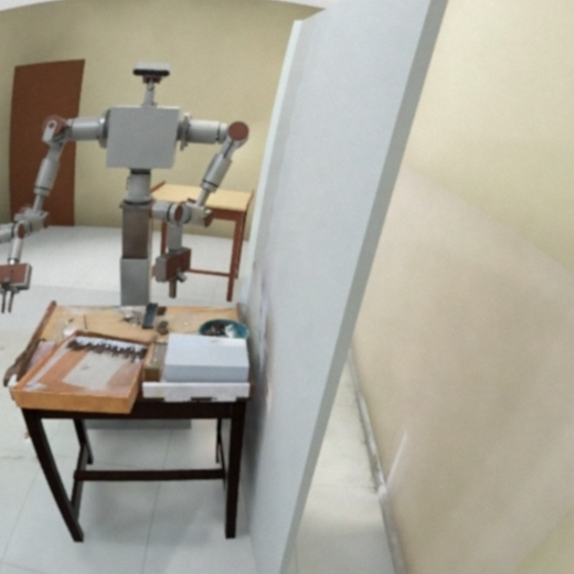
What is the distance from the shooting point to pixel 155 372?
1137 millimetres

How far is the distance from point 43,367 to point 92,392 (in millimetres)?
213

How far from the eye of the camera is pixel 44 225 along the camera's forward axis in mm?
1633

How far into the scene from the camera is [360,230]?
2.025 feet

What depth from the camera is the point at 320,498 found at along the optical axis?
1781 millimetres

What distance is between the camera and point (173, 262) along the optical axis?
138.3cm

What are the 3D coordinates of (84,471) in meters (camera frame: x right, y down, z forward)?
(-0.896, 0.727, 1.514)

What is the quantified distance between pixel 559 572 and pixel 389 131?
0.960m

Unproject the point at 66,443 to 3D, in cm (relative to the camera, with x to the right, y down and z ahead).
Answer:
(-117.0, 73.0, 184.8)

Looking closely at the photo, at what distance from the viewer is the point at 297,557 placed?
1.463 m

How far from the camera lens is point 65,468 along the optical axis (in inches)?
66.97

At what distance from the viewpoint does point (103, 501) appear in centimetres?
157.6

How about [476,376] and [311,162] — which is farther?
[476,376]

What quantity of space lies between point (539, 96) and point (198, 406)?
1457mm

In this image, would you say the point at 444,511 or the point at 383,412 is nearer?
the point at 444,511

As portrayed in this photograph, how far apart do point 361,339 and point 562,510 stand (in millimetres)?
2092

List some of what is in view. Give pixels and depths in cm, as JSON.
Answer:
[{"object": "shallow orange-brown tray", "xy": [85, 381], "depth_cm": 107.4}, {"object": "white box", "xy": [216, 363], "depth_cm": 114.5}]

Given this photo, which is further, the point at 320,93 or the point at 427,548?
the point at 427,548
